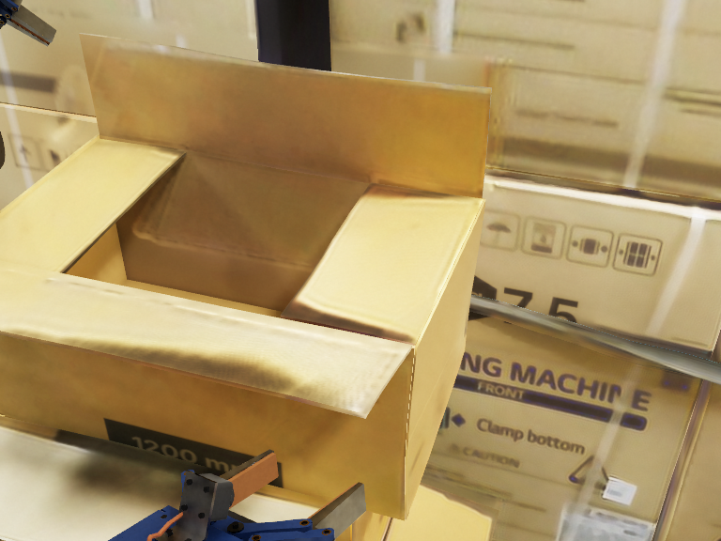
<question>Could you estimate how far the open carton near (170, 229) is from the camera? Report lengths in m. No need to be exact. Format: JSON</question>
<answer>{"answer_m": 1.24}</answer>
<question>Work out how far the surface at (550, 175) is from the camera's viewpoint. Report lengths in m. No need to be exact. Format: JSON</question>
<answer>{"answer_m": 1.17}</answer>
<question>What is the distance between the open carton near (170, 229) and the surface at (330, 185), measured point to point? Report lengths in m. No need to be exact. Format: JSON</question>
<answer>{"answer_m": 0.28}</answer>
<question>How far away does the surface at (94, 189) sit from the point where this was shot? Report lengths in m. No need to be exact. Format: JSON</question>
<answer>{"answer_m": 1.07}</answer>
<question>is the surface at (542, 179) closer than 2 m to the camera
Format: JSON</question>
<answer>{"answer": true}</answer>
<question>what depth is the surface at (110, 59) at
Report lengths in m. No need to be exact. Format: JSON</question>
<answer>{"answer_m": 1.11}</answer>
